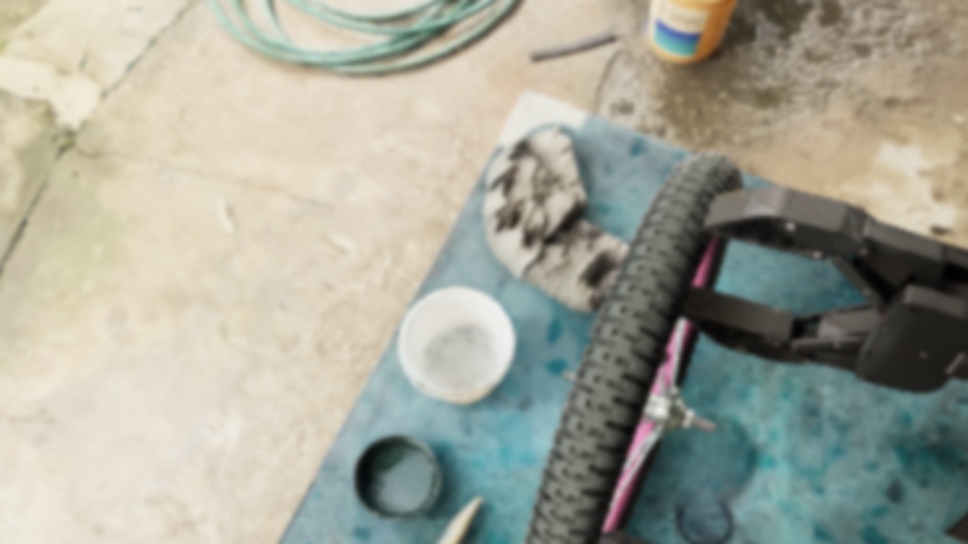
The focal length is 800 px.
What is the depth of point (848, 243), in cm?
43.3
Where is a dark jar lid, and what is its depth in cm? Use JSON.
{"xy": [387, 492], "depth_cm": 84.5}
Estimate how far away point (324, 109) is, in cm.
178.2
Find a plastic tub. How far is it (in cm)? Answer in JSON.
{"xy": [453, 366], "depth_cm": 88.0}
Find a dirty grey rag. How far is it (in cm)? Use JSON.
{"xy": [537, 185], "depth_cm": 90.7}
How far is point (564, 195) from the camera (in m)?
0.89
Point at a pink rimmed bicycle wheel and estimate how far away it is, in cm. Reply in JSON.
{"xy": [640, 327], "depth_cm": 46.1}
